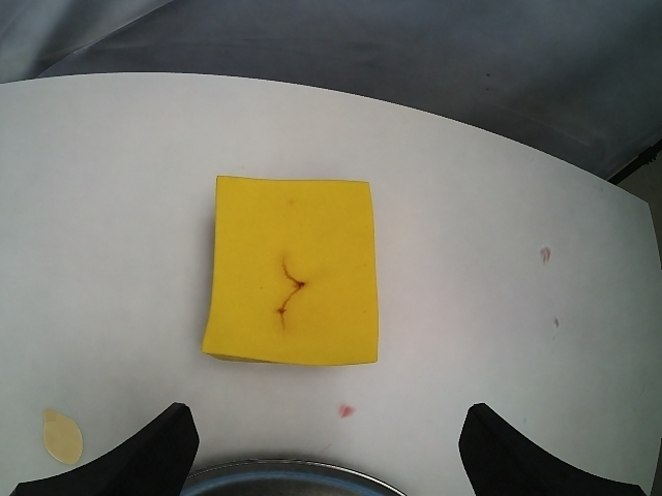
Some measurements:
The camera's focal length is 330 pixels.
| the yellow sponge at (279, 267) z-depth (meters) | 0.190 |
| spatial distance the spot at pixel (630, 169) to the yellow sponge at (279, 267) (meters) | 0.915 |
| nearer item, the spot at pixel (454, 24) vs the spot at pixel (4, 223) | spot at pixel (4, 223) |
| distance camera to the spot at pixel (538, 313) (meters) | 0.265 |
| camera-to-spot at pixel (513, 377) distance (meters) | 0.243 |
